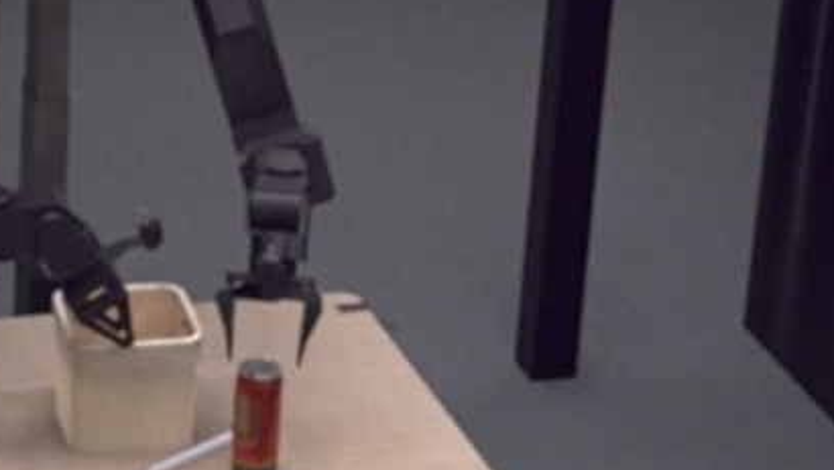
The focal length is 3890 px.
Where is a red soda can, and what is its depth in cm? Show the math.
Location: (261, 375)
Edge pixels: (232, 422), (280, 425)
Size in pixels = sqrt((280 - 232)^2 + (425 - 422)^2) = 48 px
Physical size: about 5.6 cm
Distance = focal length * physical size / size in pixels = 3890 * 5.6 / 48 = 453.8 cm
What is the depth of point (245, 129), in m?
4.813
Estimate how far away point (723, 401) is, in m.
6.274
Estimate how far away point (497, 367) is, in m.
6.331
